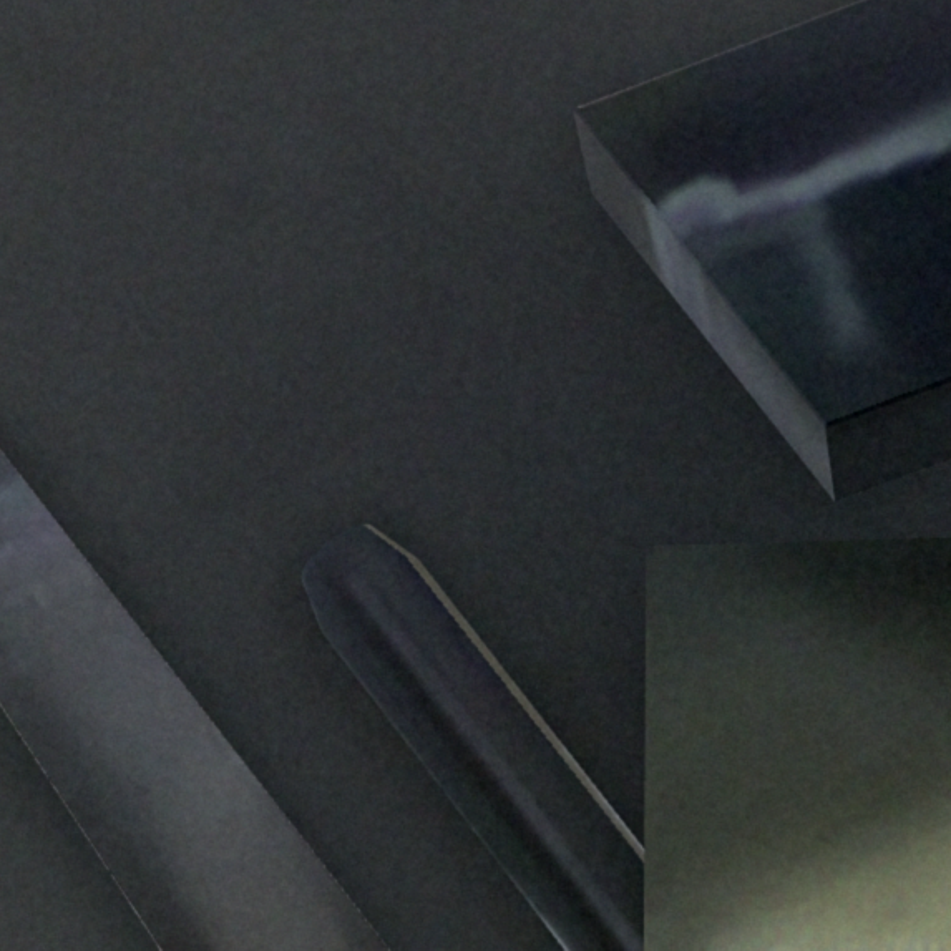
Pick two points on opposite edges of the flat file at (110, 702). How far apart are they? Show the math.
True size ≈ 1.5 cm
Edge pixels: (36, 760), (164, 661)
Size in the image = √((164 − 36)² + (760 − 661)²) = 162 px
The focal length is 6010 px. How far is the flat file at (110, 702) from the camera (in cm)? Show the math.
Depth = focal length × true size ÷ size in the image = 6010 × 1.5 ÷ 162 = 55.6 cm
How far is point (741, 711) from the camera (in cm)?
51.5
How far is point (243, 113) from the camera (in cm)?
56.8
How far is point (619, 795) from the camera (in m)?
0.543
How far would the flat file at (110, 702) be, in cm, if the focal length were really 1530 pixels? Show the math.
Depth = focal length × true size ÷ size in the image = 1530 × 1.5 ÷ 162 = 14.2 cm
